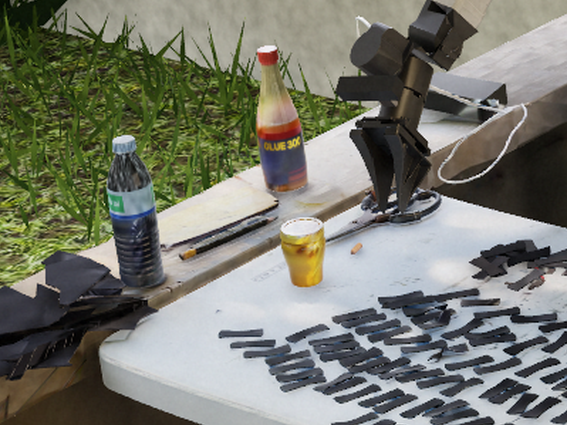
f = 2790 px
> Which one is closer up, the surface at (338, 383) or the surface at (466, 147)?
surface at (338, 383)
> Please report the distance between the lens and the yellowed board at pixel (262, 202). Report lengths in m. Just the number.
3.96
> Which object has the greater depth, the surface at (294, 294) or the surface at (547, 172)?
surface at (547, 172)
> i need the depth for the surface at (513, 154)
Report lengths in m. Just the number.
4.27
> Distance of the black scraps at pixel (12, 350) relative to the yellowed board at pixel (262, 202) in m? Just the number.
0.54
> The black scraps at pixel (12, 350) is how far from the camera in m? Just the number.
3.57
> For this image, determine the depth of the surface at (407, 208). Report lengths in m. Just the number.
3.91
